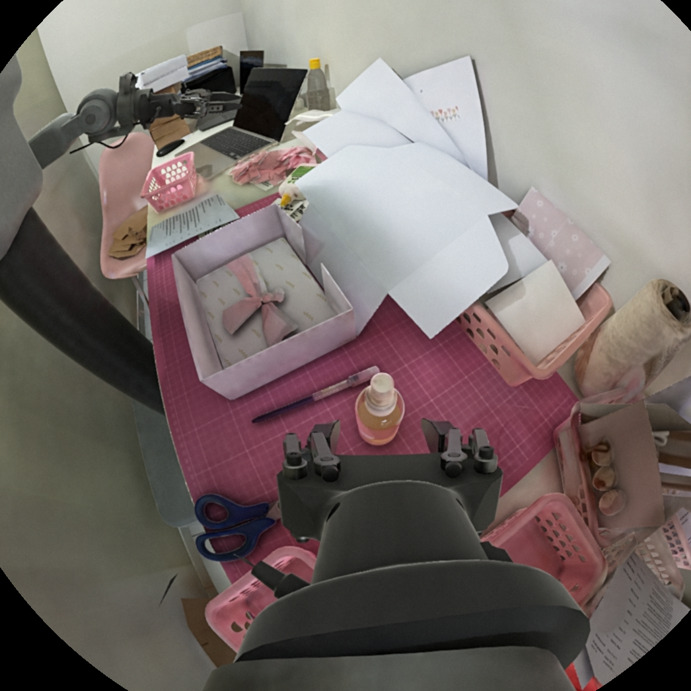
depth at the cream roll @ (x=647, y=345):
7 inches
the empty pink basket @ (x=522, y=533) camera distance:
9 inches
distance camera to the point at (x=181, y=198):
21 inches
the white folded sheet @ (x=380, y=220) vs the point at (x=274, y=92) farther:
The point at (x=274, y=92)
depth at the point at (x=133, y=329):
19 inches
